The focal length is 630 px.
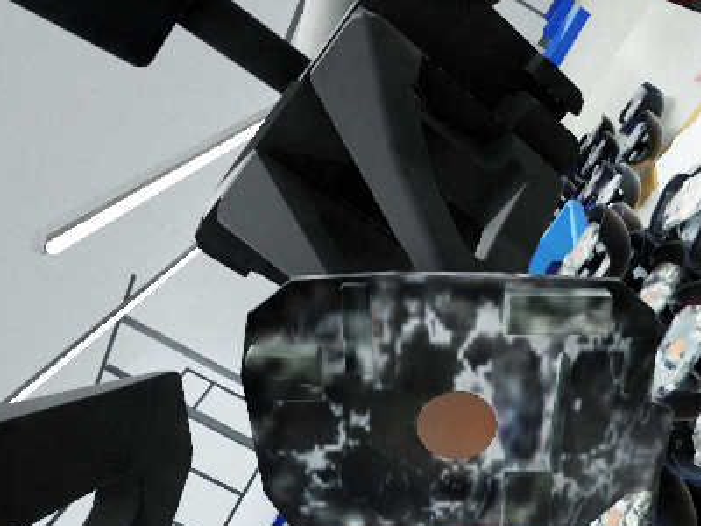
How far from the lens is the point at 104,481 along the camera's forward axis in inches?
2.68

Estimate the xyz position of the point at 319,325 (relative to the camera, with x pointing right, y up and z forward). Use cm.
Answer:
(-0.4, -0.8, 8.2)

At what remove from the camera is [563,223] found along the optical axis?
2.728 ft

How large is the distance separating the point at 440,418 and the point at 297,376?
2.0 cm

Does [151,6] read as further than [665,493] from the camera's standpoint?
No

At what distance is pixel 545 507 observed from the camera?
8.7cm

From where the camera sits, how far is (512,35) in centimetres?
17.1

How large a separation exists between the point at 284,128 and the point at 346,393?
3.53 inches

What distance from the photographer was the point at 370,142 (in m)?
0.122

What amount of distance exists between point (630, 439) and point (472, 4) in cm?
12.5

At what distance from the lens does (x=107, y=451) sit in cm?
6.9

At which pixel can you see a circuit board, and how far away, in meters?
(565,390), 0.080 meters

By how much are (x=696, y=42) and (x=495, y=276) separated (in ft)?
3.320

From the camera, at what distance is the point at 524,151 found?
0.505 ft

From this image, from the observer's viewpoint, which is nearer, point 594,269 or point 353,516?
point 353,516

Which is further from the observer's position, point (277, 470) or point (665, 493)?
point (665, 493)

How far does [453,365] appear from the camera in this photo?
8.2cm

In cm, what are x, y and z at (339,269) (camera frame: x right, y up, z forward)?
(-0.2, -0.1, 12.5)
